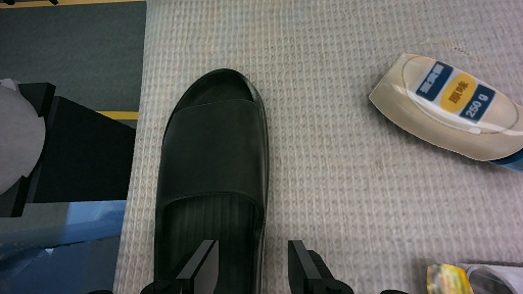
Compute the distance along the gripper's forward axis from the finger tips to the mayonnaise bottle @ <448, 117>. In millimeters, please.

63

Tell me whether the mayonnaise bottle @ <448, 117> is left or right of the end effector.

right

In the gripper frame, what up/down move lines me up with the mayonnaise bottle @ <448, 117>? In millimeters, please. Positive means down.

-88

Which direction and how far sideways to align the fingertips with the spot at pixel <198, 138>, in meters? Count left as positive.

0.051

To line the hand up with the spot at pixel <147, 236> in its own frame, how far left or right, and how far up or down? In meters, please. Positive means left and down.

0.116, 0.029

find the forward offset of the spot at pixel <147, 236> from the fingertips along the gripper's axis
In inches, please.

4.4

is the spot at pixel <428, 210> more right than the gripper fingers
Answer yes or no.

Yes

